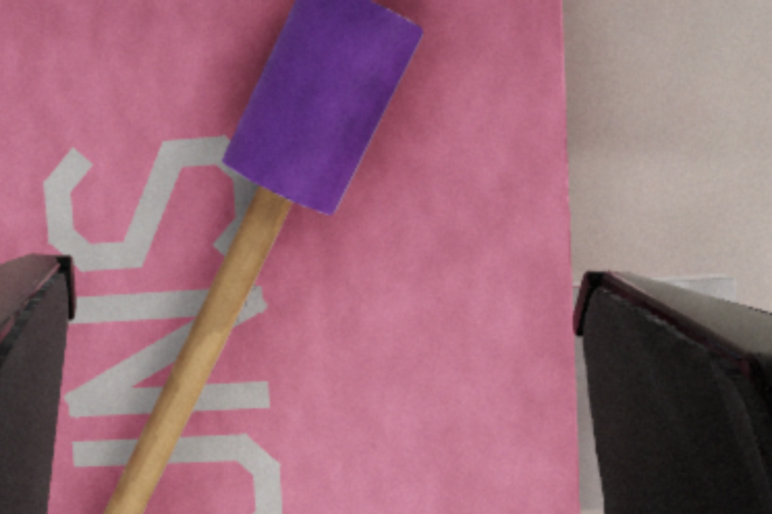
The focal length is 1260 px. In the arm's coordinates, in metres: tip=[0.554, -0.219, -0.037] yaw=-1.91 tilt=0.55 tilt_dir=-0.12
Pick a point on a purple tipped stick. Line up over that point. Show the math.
Purple tipped stick: at (339, 65)
Spot straight below the gripper: (349, 261)
Gap right in the image: about -0.001 m
Gap up in the image: about 0.021 m
Image right, in the arm's axes = (cos(yaw), sin(yaw)) = (cos(-1.91), sin(-1.91)) = (-0.333, -0.943)
Image up, in the arm's axes = (-sin(yaw), cos(yaw)) = (0.943, -0.333)
Move = gap right * image right + gap up * image up = -0.001 * (-0.333, -0.943) + 0.021 * (0.943, -0.333) = (0.020, -0.006) m
Goal = tip + move = (0.554, -0.219) + (0.020, -0.006) = (0.574, -0.225) m
Distance to move = sqrt(0.020^2 + (-0.006)^2) = 0.021 m
Lined up before the move (within 0.02 m)? 0.021 >= 0.02, so no
